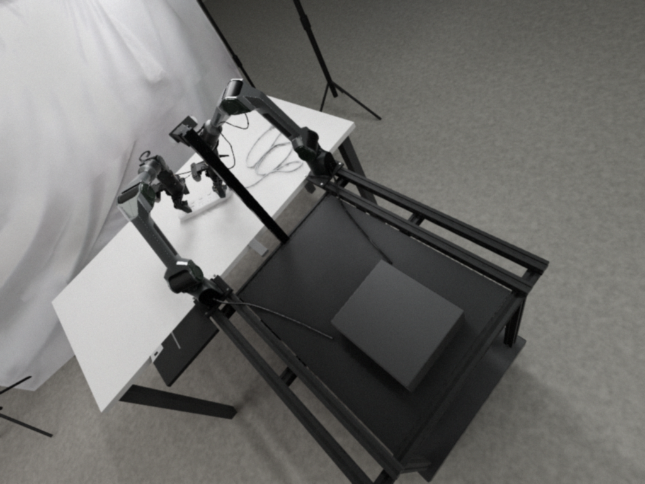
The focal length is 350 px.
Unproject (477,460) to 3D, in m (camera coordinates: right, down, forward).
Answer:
(0.589, 0.828, 1.336)

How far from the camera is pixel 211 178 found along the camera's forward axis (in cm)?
136.3

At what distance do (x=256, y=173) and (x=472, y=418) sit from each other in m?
1.22

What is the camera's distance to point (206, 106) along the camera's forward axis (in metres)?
2.00

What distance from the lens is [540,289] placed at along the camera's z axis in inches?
60.97

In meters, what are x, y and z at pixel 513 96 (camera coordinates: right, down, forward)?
(1.156, -0.885, 2.137)

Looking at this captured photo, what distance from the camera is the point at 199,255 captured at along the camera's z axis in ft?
4.48

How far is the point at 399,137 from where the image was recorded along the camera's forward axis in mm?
2319

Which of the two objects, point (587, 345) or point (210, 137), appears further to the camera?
point (587, 345)

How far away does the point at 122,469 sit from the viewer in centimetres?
187.1

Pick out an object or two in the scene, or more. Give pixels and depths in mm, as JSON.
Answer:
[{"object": "gray power cord", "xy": [257, 164], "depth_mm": 1505}]

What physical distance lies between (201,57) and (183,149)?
502mm

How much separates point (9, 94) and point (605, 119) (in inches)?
107.04

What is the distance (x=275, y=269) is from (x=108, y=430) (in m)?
1.67

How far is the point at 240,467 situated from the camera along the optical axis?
5.406 ft

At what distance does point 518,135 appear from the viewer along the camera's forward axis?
78.10 inches

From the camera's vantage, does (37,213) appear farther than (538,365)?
Yes
